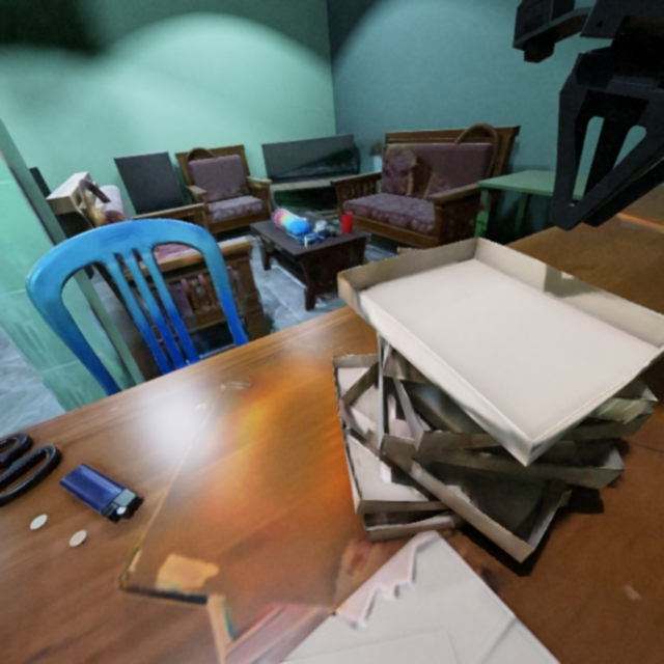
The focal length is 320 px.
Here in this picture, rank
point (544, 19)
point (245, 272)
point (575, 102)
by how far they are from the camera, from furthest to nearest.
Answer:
point (245, 272), point (544, 19), point (575, 102)

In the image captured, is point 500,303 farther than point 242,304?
No

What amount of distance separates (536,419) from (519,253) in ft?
0.55

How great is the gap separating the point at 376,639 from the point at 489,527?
94 mm

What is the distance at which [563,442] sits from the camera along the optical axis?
23.9 cm

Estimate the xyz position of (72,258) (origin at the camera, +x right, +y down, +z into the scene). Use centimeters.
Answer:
(-63.5, -17.9, 77.6)

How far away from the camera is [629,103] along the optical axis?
0.527 feet

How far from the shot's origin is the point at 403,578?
0.694 feet

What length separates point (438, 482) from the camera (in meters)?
0.21

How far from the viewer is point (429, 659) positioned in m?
0.18

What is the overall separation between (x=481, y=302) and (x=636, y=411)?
0.11 m

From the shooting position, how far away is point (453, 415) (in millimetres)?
222

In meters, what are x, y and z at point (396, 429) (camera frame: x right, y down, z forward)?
(0.048, 0.071, 0.233)

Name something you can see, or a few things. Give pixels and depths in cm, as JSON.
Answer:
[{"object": "black handled scissors", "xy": [45, 451], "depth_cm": 32.3}, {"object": "large flat cardboard sheets", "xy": [449, 601], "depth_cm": 20.0}, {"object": "cardboard lid", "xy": [521, 383], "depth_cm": 16.7}]

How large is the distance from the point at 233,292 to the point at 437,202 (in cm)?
133.1

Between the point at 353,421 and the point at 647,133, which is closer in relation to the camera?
the point at 647,133

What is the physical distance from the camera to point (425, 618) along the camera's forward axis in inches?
7.62

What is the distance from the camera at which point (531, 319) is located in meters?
0.21
